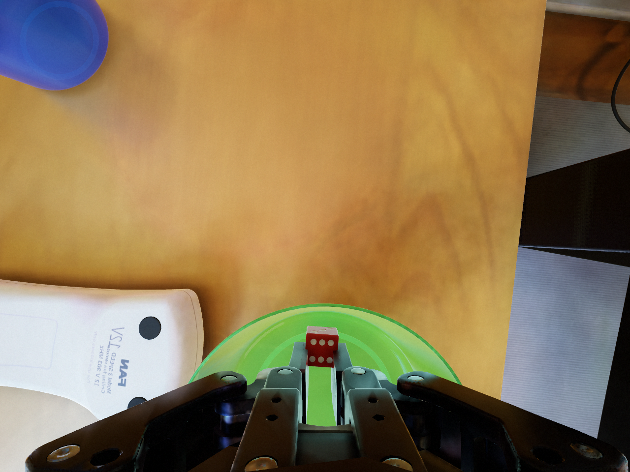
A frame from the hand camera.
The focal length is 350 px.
1. Would you say the red die at pixel column 322, row 351 lies more than 300 millimetres from where the camera is? Write 1 for yes and 0 for no.
0
2. Can you see whether the spot at pixel column 193, row 326 or the spot at pixel column 480, row 439 is farther from the camera?
spot at pixel column 193, row 326
3. Let me know whether the spot at pixel column 575, row 12 is farther from the camera than 700 millimetres. Write 1 for yes and 0 for no.
1
4. What's the 3D distance the red die at pixel column 322, row 351 to the spot at pixel column 555, row 310? (Unit: mm)
1025
5. Are the camera and the spot at pixel column 47, row 381 separated by more than 80 millimetres? Write 1 for yes and 0 for no.
1
6. What's the range from the camera to the spot at pixel column 173, row 364? (Unit: mm)
145
7. So is the spot at pixel column 555, row 310 further from the camera than 2000 millimetres, would you say? Write 1 for yes and 0 for no.
0
8. Find the distance between the spot at pixel column 560, row 98 and the camera. (Unit: mm)
939
